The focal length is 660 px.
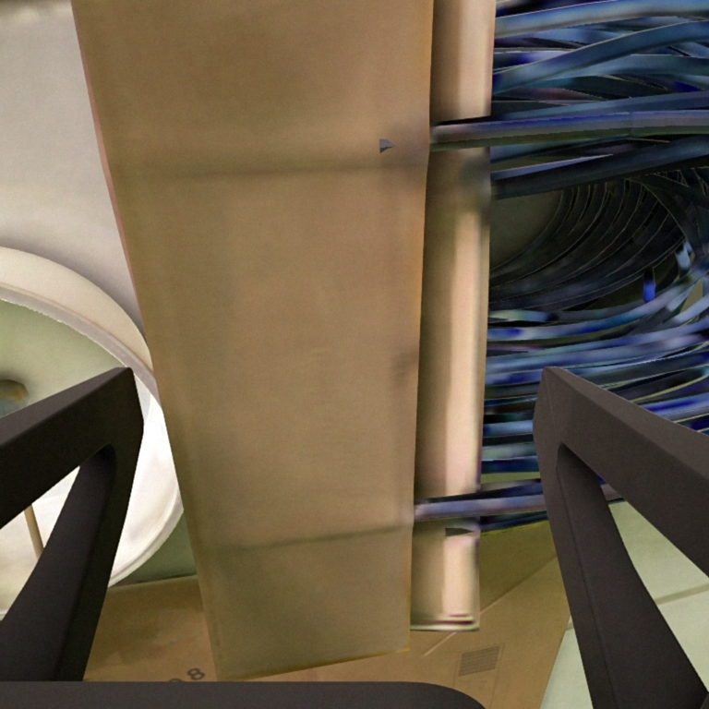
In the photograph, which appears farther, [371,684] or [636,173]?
[636,173]

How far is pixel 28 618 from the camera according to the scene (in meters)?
0.095

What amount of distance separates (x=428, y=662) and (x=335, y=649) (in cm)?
18.9

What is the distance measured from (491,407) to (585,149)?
84mm

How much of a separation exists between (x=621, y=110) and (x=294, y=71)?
5.0cm

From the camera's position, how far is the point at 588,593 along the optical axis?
9.8 cm

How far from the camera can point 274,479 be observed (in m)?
0.126

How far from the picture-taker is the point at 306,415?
11.9 cm

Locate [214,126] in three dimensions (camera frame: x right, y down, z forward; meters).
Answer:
(-0.019, -0.031, 0.091)

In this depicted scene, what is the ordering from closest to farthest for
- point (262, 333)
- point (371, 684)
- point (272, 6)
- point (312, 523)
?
point (371, 684) → point (272, 6) → point (262, 333) → point (312, 523)

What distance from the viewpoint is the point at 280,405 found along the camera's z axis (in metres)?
0.117

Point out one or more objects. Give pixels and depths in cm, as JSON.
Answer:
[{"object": "brown cardboard strip", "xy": [301, 435], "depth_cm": 12.1}]

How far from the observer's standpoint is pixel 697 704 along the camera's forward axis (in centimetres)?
8.9

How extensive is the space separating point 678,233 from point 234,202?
0.526 feet

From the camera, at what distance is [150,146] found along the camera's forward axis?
91 mm

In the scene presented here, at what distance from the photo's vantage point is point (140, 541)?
18.9cm

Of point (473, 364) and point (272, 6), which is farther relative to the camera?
point (473, 364)

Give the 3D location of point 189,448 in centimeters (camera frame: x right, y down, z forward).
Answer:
(-3.0, 1.7, 12.0)
